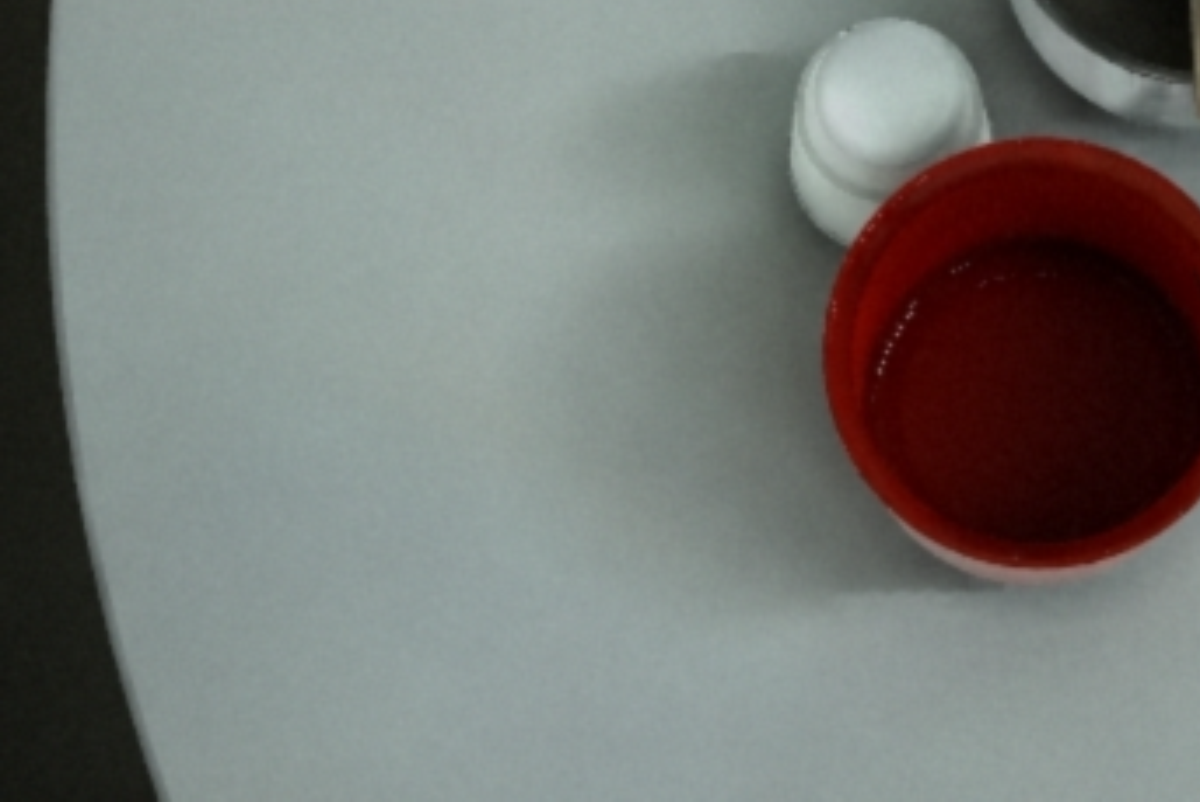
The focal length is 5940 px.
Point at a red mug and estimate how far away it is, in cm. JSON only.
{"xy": [967, 313], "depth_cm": 132.3}
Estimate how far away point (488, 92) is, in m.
1.336
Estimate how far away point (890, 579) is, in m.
1.314
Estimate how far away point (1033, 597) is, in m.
1.313
